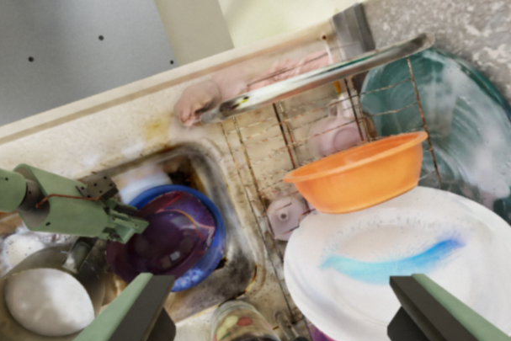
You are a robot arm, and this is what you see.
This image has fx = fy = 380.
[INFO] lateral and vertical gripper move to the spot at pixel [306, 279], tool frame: 0.046 meters right, then 0.106 meters down
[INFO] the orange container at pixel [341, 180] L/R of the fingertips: Right
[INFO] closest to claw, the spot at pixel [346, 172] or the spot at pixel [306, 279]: The spot at pixel [346, 172]
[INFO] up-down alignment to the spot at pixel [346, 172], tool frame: 0.016 meters up
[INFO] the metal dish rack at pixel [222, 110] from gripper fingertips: 0.267 meters
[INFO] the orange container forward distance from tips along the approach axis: 0.224 meters
